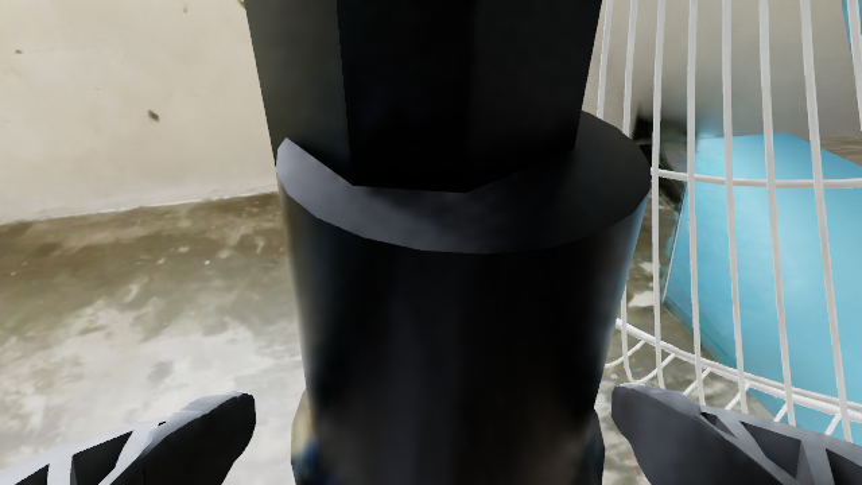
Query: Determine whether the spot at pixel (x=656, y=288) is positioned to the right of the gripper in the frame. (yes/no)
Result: yes
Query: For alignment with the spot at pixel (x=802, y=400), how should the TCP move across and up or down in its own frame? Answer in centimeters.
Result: right by 11.1 cm; down by 1.2 cm
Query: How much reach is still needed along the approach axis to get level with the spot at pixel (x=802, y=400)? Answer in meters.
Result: 0.033 m
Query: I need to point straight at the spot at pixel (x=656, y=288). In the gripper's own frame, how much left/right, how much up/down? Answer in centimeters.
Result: right by 5.7 cm; up by 2.6 cm
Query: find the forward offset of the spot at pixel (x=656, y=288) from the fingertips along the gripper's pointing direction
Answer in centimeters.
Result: 1.6 cm
